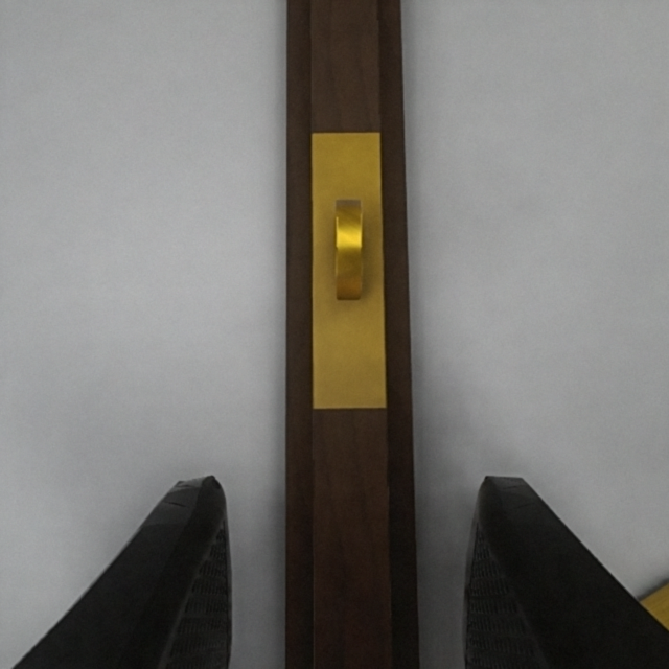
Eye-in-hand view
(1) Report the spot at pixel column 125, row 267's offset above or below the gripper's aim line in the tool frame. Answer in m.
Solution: 0.011 m up
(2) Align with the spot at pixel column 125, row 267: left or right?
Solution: Left
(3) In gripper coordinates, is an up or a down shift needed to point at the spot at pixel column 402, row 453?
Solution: Down
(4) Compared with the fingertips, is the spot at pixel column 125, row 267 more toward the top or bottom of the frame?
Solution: Top
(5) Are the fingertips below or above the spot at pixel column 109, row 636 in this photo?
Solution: Above
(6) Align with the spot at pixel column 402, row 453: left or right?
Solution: Right
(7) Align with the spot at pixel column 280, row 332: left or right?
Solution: Left
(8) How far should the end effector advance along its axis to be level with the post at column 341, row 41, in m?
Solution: 0.076 m
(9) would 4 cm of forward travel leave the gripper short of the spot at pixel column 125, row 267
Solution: Yes
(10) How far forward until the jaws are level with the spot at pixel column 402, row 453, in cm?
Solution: 4.0 cm
